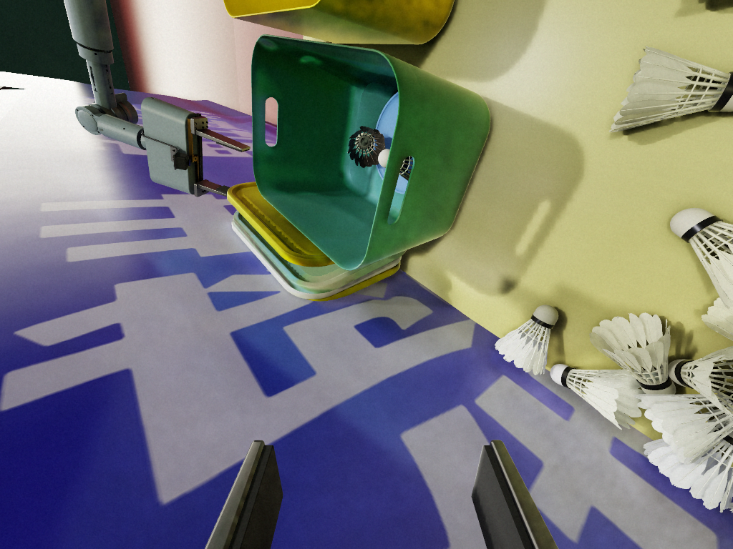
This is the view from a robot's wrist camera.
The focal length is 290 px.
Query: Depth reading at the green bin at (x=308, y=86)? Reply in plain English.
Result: The distance between the lens and the green bin at (x=308, y=86) is 48.8 cm.
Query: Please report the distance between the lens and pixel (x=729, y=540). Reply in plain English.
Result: Pixel (x=729, y=540) has a depth from the camera of 25.3 cm.
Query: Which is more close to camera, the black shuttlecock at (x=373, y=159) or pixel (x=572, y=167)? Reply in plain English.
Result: Of the black shuttlecock at (x=373, y=159) and pixel (x=572, y=167), the one in front from the camera's view is pixel (x=572, y=167).
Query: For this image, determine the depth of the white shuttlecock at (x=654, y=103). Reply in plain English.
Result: The white shuttlecock at (x=654, y=103) has a depth from the camera of 23.5 cm.
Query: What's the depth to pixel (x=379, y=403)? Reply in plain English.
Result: Pixel (x=379, y=403) lies at roughly 29.9 cm from the camera.
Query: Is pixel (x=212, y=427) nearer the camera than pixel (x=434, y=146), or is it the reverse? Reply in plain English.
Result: Depth-wise, of pixel (x=212, y=427) and pixel (x=434, y=146), the nearer is pixel (x=212, y=427).
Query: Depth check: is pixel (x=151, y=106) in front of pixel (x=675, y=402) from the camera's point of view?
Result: no
